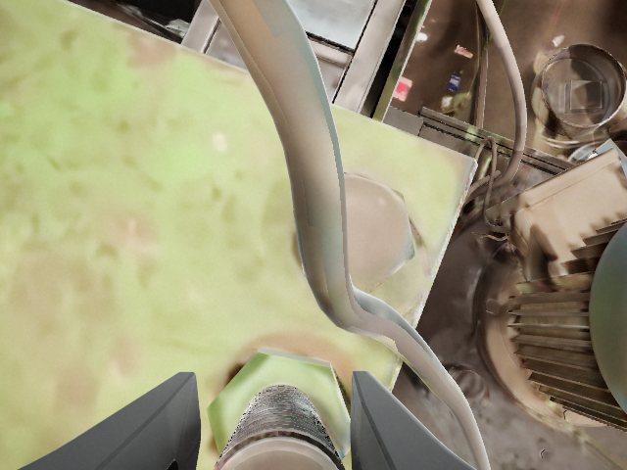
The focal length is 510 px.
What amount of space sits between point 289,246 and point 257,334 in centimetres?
3.1

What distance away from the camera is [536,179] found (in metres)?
0.659

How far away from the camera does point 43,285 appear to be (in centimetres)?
17.1

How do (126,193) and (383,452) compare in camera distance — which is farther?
(126,193)

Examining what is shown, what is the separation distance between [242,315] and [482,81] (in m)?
1.366

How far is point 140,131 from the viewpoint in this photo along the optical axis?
0.179 m

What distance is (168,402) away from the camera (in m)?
0.071

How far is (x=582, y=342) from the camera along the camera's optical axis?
439 millimetres

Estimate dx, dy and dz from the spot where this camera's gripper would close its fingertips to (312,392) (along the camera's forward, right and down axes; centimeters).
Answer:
(5.5, 0.6, 1.6)

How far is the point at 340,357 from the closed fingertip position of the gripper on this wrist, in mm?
78

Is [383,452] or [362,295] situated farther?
[362,295]

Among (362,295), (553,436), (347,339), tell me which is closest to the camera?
(362,295)

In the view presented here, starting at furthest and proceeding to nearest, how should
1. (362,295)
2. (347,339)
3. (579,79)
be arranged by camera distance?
(579,79) > (347,339) > (362,295)

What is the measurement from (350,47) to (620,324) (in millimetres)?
294

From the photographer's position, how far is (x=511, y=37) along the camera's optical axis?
4.638 ft

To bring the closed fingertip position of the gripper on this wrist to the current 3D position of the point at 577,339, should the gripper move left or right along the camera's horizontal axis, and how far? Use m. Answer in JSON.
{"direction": "right", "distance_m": 0.245}

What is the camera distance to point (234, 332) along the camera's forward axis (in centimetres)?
16.8

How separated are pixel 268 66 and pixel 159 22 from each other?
2.415ft

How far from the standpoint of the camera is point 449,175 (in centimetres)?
17.5

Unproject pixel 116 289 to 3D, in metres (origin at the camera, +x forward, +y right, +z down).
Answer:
(0.171, -0.066, 0.018)

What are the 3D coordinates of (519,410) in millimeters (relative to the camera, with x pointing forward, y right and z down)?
(616, 251, 214)

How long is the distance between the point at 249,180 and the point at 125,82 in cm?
5.8

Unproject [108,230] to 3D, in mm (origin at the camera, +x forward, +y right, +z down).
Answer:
(174, -70, -2)

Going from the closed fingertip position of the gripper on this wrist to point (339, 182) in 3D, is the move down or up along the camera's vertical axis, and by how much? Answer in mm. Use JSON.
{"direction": "up", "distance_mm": 38}

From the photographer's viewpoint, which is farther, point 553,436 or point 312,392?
point 553,436

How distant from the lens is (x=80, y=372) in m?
0.167

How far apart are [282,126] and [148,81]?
12.3cm
